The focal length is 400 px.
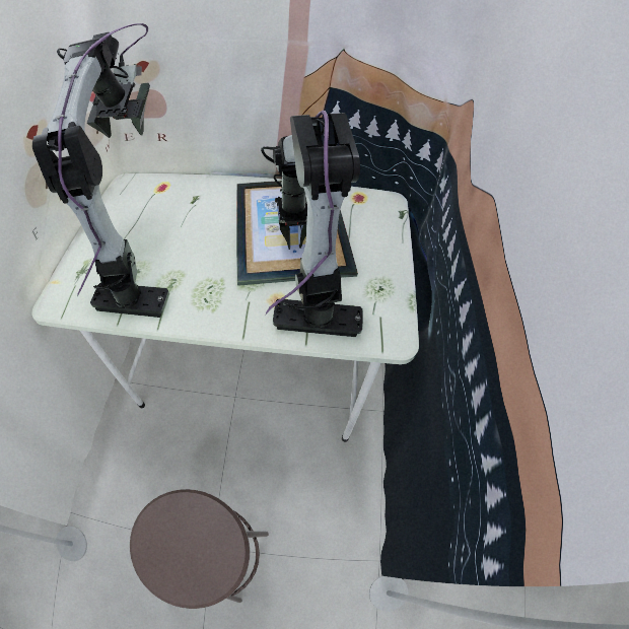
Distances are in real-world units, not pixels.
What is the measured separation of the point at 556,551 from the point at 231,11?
1.206 m

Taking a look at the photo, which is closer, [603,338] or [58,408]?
[603,338]

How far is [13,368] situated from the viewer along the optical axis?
82.3 cm

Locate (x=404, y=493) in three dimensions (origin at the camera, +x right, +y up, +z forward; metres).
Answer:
(0.241, -0.482, 0.990)

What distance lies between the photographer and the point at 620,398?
0.283 m

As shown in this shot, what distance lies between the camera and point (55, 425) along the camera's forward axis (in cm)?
101.8

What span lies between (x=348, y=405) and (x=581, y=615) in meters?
1.394

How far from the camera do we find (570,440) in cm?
35.1

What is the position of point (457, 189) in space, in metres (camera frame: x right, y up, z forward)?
(0.301, 0.267, 0.788)

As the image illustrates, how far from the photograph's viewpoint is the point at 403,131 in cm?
103.2

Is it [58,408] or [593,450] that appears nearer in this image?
[593,450]

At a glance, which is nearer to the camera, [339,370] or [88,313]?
[88,313]

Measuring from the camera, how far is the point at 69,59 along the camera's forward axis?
541 millimetres

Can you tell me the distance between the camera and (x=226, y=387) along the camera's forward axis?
1603 mm

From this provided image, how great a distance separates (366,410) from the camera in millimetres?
1579

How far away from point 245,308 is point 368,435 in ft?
2.794

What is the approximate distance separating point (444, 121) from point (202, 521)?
1200mm
